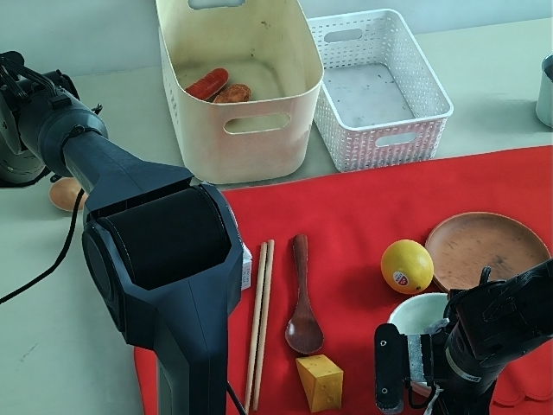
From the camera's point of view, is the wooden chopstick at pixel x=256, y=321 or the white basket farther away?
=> white basket
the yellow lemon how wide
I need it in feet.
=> 0.2
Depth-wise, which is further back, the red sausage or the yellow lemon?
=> red sausage
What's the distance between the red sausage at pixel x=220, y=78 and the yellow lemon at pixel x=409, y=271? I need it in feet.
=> 1.3
